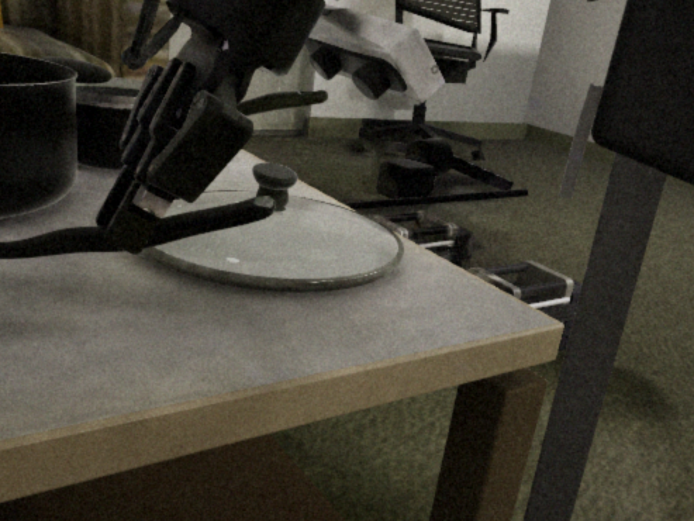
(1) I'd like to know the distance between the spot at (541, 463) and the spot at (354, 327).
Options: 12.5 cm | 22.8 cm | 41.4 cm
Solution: 22.8 cm
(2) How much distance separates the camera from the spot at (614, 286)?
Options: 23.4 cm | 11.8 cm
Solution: 23.4 cm
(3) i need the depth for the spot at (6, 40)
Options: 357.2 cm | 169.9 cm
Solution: 169.9 cm
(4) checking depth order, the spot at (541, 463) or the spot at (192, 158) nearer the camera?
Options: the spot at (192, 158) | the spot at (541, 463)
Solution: the spot at (541, 463)
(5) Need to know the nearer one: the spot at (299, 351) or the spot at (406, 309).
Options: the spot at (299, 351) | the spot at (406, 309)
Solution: the spot at (299, 351)
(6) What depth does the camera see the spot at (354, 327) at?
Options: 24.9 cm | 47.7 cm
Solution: 47.7 cm
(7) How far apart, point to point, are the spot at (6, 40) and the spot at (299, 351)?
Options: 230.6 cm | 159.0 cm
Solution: 159.0 cm
